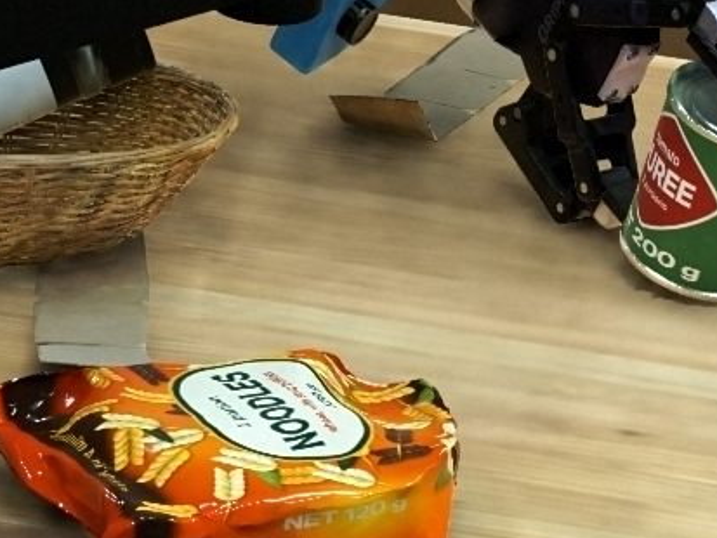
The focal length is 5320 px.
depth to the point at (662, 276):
2.16 m
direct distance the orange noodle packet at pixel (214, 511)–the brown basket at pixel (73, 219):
0.28 m
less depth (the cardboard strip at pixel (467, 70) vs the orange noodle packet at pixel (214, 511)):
The orange noodle packet
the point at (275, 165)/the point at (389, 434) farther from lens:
The point at (275, 165)
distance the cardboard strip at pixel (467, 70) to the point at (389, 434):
0.51 m
